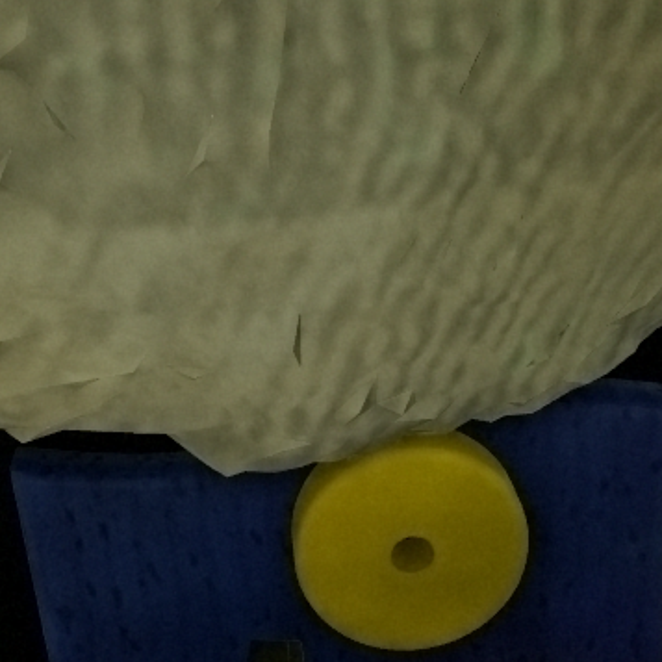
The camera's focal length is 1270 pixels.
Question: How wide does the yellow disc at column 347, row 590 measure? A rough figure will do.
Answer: 4 centimeters wide.

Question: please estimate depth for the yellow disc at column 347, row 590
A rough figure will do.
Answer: 20 centimeters or so.

